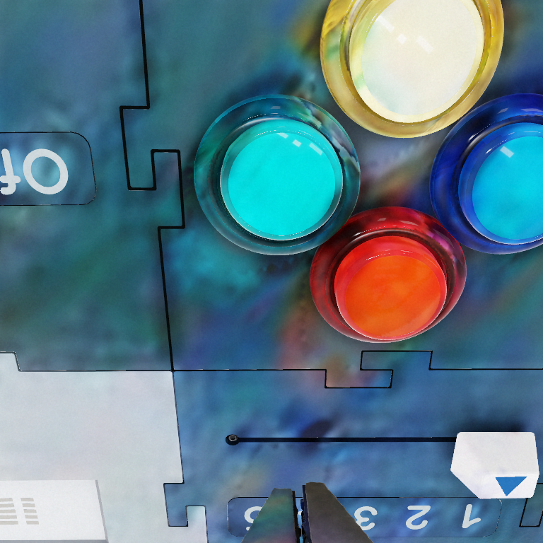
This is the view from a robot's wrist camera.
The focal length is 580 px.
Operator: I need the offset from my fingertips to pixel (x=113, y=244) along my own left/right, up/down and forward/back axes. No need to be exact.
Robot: 4 centimeters to the left, 4 centimeters up, 4 centimeters forward
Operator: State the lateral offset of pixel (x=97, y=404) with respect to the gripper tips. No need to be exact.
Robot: 5 centimeters to the left
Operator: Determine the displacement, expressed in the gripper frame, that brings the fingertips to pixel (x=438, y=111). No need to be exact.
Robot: 3 centimeters to the right, 7 centimeters up, 3 centimeters forward
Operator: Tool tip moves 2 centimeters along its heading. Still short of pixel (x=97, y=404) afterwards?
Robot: Yep
